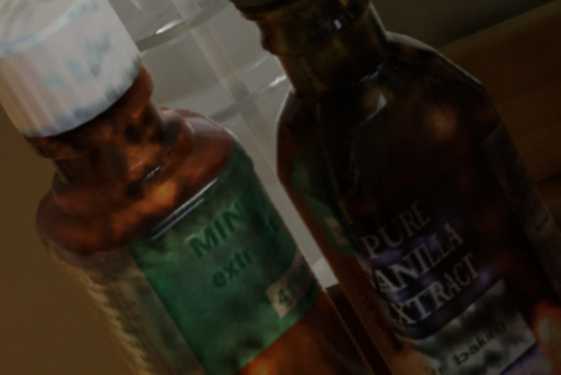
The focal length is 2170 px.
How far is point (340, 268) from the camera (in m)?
0.429
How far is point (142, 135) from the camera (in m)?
0.409
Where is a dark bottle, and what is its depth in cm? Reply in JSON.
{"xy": [443, 208], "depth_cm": 41.4}
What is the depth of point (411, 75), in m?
0.407
